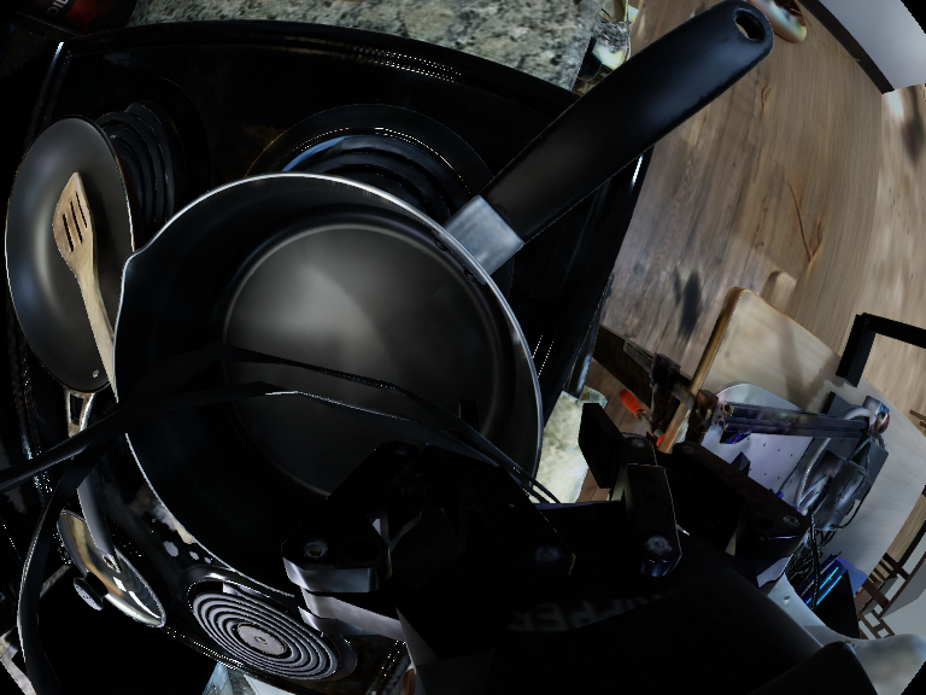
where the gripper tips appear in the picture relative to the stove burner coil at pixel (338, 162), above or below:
below
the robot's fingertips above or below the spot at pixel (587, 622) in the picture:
above
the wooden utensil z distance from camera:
18.1 cm
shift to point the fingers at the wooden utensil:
left 31.5 cm and up 10.6 cm
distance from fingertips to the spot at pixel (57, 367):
37.8 cm
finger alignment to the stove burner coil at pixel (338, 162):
left 10.2 cm and up 12.9 cm
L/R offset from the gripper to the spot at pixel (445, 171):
left 3.9 cm
